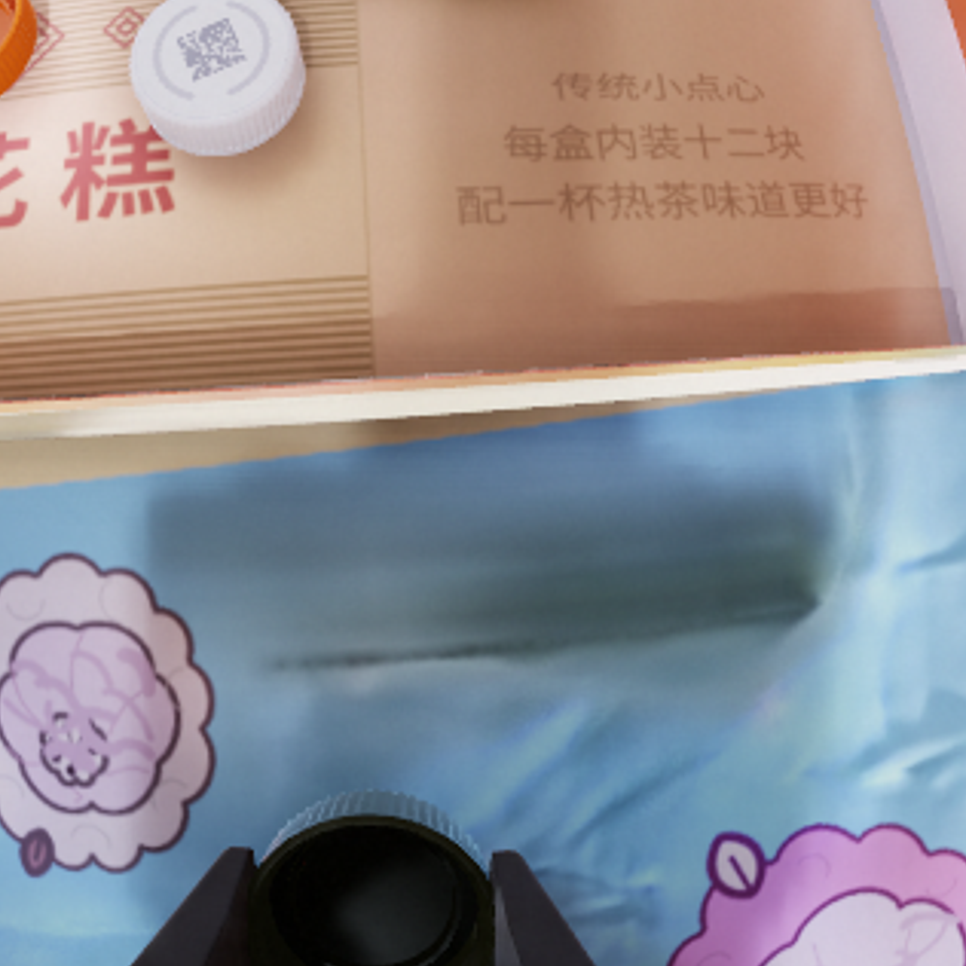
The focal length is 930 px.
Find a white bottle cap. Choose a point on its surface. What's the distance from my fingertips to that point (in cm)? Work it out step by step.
Where the fingertips would meet: pixel (372, 883), depth ~ 10.1 cm
White bottle cap: pixel (215, 56), depth ~ 14.8 cm
Ahead = object depth - fingertip depth = 14.8 - 10.1 = 4.7 cm
Right of the fingertips ~ -2.8 cm
Down from the fingertips ~ -11.6 cm
Distance = sqrt(ahead**2 + right**2 + down**2) = sqrt(4.7**2 + (-2.8)**2 + (-11.6)**2) = 12.8 cm
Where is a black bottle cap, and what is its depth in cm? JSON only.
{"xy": [343, 894], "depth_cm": 10.6}
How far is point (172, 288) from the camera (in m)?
0.154
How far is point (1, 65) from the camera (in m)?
0.153
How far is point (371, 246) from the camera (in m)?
0.155
